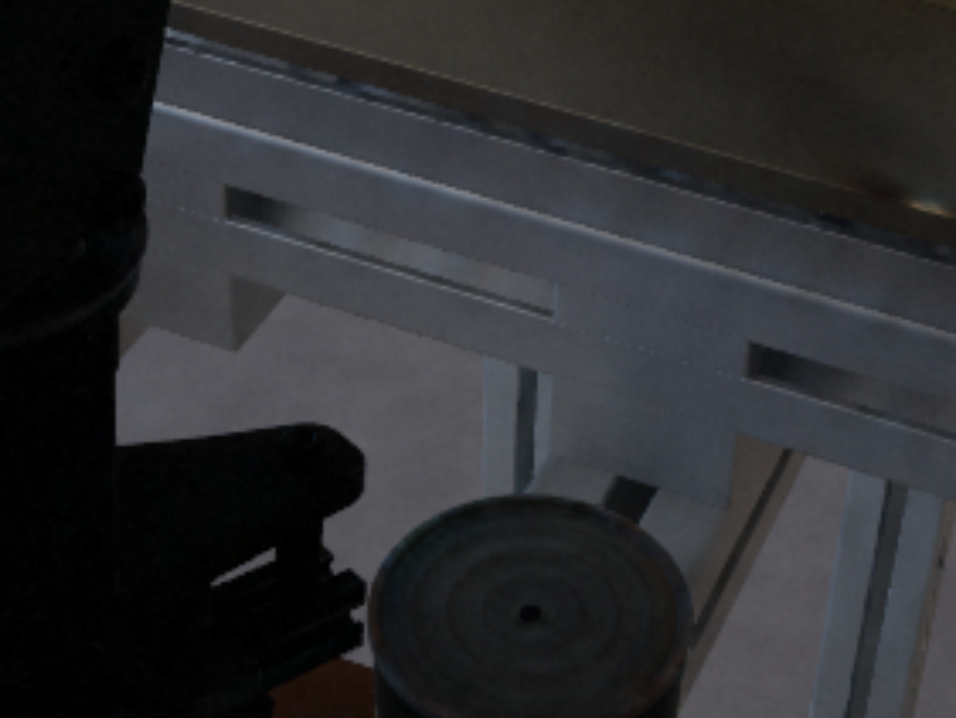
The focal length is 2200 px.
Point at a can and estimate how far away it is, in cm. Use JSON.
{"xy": [505, 668], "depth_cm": 28.1}
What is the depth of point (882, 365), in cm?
38.0
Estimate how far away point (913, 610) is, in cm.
85.2
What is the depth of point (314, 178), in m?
0.404
